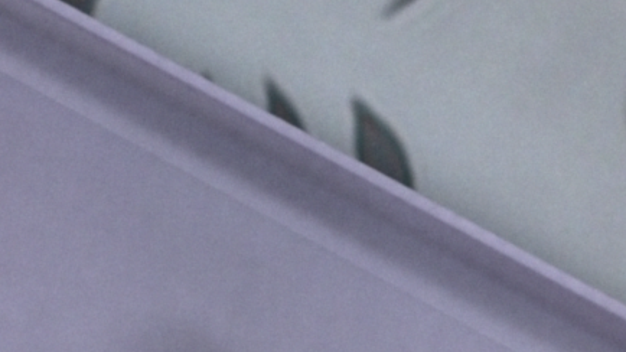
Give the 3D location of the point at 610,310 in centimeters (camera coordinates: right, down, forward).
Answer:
(4.2, 1.9, 14.6)

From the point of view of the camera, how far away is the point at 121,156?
15.8cm

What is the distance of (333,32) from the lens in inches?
6.60

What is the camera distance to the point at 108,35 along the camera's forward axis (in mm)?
148

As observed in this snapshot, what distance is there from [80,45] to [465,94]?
0.205ft

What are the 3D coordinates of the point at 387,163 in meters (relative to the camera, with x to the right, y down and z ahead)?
(0.012, -0.002, 0.165)

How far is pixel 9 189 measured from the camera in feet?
0.512

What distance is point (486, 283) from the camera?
0.157 m

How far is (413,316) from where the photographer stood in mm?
157

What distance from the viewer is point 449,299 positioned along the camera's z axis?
15.8 centimetres

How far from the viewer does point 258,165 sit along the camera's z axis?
158 millimetres

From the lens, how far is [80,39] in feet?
0.500

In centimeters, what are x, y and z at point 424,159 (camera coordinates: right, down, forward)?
(1.8, -0.3, 16.5)
